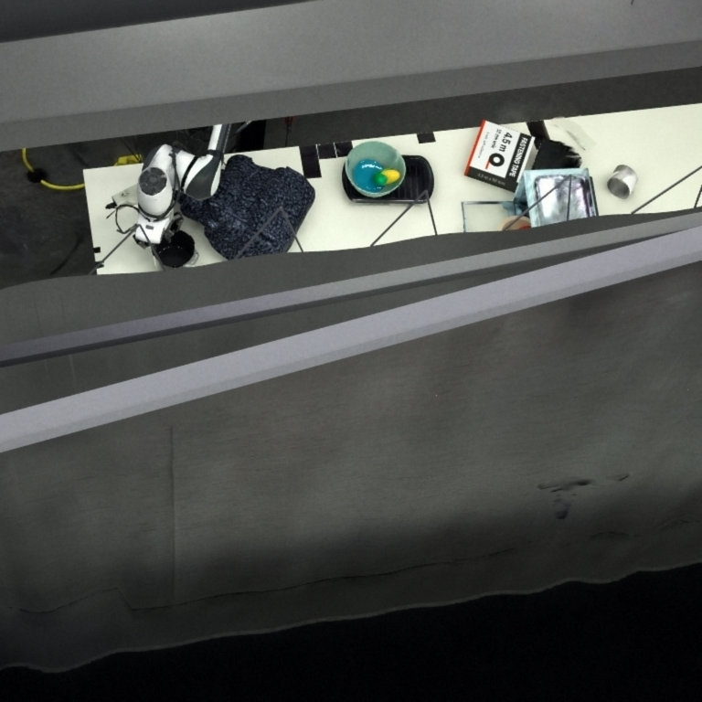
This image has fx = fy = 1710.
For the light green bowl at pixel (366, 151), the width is 0.5 feet.
